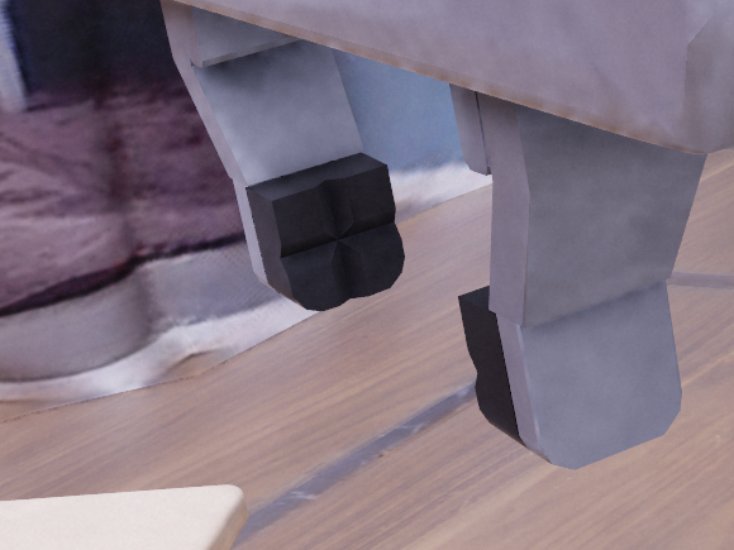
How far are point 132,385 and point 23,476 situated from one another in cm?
10.3

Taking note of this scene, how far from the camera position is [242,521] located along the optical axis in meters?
0.518

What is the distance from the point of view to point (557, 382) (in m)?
0.208

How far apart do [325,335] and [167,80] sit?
0.504 ft

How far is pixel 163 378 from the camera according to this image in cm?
97.3

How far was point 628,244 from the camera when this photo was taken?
201mm

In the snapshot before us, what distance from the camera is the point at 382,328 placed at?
3.277ft

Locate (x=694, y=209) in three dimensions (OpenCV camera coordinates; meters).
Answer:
(0.183, -0.037, 1.111)

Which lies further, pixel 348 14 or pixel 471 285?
pixel 471 285

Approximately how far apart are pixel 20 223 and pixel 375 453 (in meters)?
0.221

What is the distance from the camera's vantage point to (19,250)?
3.088 feet

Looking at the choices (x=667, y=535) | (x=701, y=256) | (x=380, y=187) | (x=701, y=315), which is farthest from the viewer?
(x=701, y=256)

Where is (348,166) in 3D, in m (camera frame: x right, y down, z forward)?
(-0.003, -0.015, 0.275)

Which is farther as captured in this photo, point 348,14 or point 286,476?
point 286,476

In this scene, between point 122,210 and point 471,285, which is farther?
point 471,285

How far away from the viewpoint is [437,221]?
1.178m

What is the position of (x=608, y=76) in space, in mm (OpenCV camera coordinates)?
(18, -15, 152)

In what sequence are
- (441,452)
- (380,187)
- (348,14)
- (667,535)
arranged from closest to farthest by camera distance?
(348,14)
(380,187)
(667,535)
(441,452)

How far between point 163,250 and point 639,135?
2.735 ft

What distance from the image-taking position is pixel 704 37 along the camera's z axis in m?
0.140

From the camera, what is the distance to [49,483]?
2.842ft

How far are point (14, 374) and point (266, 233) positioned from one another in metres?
0.703

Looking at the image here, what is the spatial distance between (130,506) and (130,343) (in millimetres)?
455
